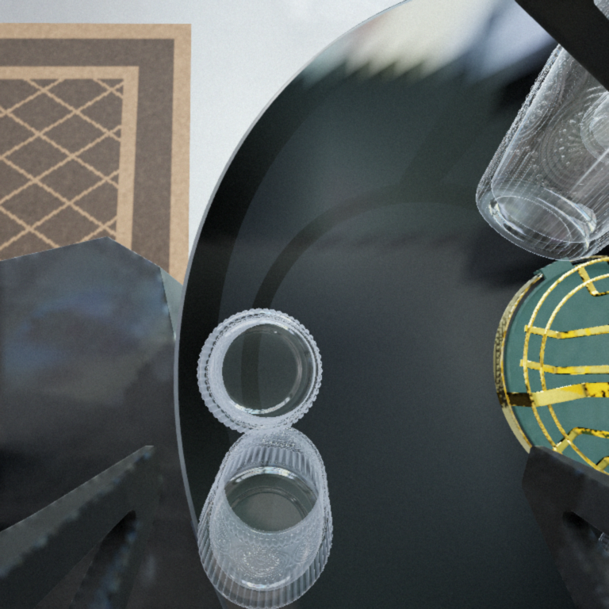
the spot at pixel [537, 418] vs the clear glass at pixel [257, 396] nearer camera - the clear glass at pixel [257, 396]
spatial distance the clear glass at pixel [257, 396] to the spot at pixel [568, 489] - 14 centimetres
the spot at pixel [568, 489] camera distance - 8 centimetres
